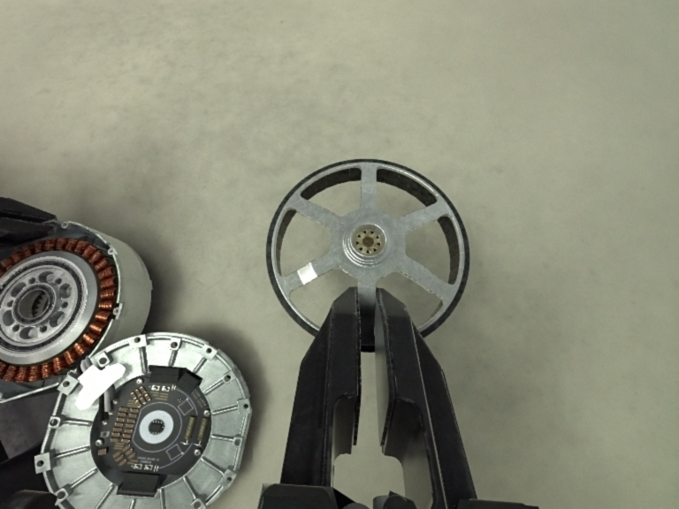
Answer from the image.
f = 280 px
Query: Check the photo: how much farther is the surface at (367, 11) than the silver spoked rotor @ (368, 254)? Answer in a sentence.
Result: In this image, the surface at (367, 11) is behind the silver spoked rotor @ (368, 254) by roughly 5.8 in.
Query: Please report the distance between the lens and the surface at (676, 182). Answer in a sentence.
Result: The surface at (676, 182) lies at roughly 7.5 in from the camera.
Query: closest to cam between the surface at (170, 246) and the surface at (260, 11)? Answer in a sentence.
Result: Of the surface at (170, 246) and the surface at (260, 11), the lower depth value goes to the surface at (170, 246).
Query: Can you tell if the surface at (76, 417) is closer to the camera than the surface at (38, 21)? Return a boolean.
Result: true
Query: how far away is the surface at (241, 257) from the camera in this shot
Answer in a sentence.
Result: Looking through the camera, the surface at (241, 257) is about 7.4 in away.
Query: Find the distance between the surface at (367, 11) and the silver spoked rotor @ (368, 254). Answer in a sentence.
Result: The Euclidean distance from the surface at (367, 11) to the silver spoked rotor @ (368, 254) measures 10.5 in.
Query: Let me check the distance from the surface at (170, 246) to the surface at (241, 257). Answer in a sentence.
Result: The segment joining the surface at (170, 246) and the surface at (241, 257) has a length of 2.0 in.
